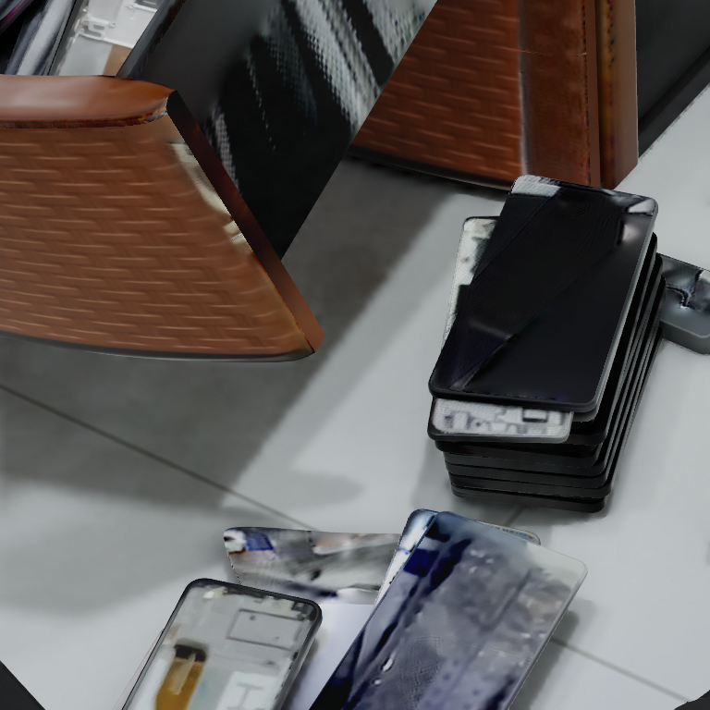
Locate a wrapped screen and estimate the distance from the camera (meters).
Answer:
[435, 619], 1.425 meters

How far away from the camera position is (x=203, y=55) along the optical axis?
4.403ft

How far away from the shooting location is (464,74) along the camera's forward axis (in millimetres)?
1677

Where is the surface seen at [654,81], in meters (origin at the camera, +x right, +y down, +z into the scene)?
(0.189, -0.172, 1.747)

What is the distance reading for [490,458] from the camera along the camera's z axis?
1.52 metres

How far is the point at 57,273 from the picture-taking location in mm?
1414

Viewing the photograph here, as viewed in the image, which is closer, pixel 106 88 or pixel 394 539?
pixel 106 88

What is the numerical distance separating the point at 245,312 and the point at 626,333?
0.810 feet

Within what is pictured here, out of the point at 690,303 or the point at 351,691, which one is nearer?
the point at 351,691

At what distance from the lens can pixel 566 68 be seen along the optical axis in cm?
164.7

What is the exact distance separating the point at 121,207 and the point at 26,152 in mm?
56

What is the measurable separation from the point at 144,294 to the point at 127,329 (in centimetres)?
4.5

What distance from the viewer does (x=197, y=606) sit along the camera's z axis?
1.45 metres

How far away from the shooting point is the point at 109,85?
1.28 meters

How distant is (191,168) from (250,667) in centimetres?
27.1

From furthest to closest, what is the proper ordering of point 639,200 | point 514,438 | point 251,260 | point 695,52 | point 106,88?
1. point 695,52
2. point 639,200
3. point 514,438
4. point 251,260
5. point 106,88

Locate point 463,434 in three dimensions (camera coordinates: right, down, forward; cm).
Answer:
(5.7, 4.2, 146.6)

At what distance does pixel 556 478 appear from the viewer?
151.3 centimetres
